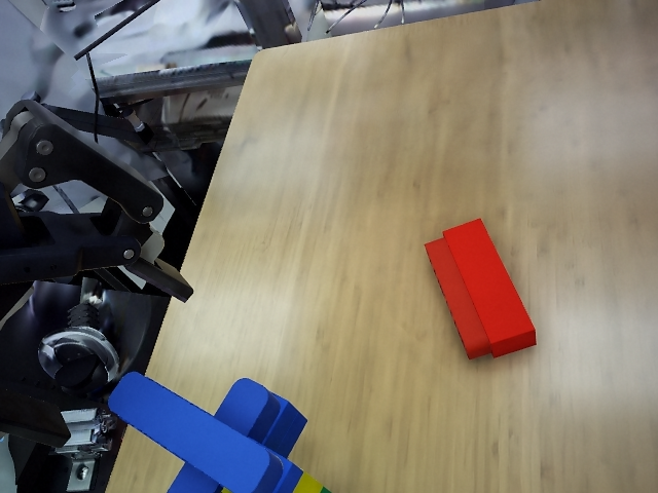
(1) The red building block seen at column 487, row 291 or pixel column 372, row 84: which one is nearer the camera?
Solution: red building block seen at column 487, row 291
(2) how far away is the blue building block seen at column 256, row 470 from the camera in this shot
Measure in cm. A rough figure will do.
Solution: 31
(3) nearer the camera? pixel column 60, row 111 or pixel column 178, row 434
Solution: pixel column 178, row 434
(4) What depth would a depth sensor at the camera report for pixel column 476, row 44? Measure in cm. A rough figure will do.
Solution: 76
(5) So which is further, pixel column 199, row 376 or pixel column 99, row 124?
Solution: pixel column 99, row 124
(6) I'm wondering how far the red building block seen at column 487, row 291 is from the blue building block seen at column 256, row 470. Measure in cm. A rough figure will do.
Solution: 29
